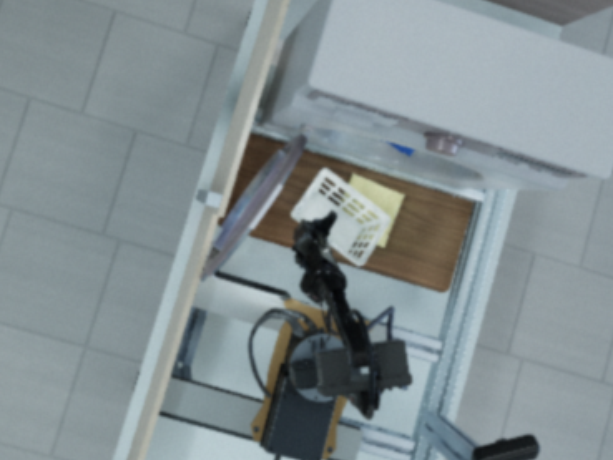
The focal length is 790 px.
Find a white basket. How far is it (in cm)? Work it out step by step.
Position in the image: (316, 208)
Opposite edges: (307, 191), (376, 243)
Size in the image = sqrt((376 - 307)**2 + (243 - 191)**2) = 86 px
Physical size ~ 14.6 cm
Depth = focal length * physical size / size in the image = 790 * 14.6 / 86 = 134.1 cm
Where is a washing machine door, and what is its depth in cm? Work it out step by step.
Position in the image: (278, 168)
Opposite edges: (201, 282), (300, 132)
Size in the image = sqrt((300 - 201)**2 + (282 - 132)**2) = 180 px
Physical size ~ 25.5 cm
Depth = focal length * physical size / size in the image = 790 * 25.5 / 180 = 111.9 cm
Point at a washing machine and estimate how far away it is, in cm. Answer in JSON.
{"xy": [572, 110], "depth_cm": 93.3}
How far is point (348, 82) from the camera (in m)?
0.904
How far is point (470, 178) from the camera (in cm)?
120.7
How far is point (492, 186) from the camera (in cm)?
120.1
